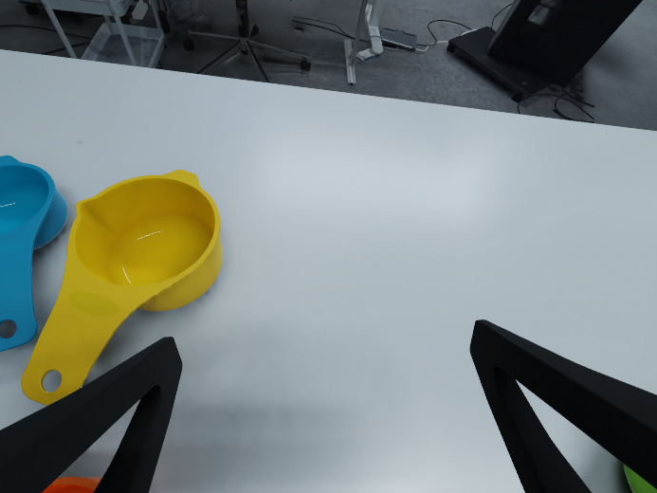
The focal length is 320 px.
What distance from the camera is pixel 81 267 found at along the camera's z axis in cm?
17.5

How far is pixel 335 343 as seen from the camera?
0.230 metres

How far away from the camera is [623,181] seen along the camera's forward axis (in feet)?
1.209

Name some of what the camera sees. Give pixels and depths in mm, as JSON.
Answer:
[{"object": "yellow measuring cup", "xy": [120, 250], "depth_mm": 231}]

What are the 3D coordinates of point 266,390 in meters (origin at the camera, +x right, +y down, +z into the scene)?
(-0.040, 0.093, 0.208)

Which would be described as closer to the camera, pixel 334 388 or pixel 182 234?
pixel 334 388

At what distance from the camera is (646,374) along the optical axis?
0.255m

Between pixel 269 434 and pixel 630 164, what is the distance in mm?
482

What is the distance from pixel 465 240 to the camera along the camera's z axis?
0.294m

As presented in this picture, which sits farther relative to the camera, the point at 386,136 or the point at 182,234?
the point at 386,136

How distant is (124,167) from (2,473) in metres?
0.282

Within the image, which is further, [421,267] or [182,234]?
[421,267]

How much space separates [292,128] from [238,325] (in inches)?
8.27

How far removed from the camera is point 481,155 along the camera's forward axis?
0.355 metres

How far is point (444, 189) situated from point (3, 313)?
348 mm

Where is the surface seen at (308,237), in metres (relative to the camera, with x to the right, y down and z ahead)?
(-0.017, -0.008, 0.270)

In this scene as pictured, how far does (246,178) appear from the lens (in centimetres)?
29.2

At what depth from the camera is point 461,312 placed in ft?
0.844
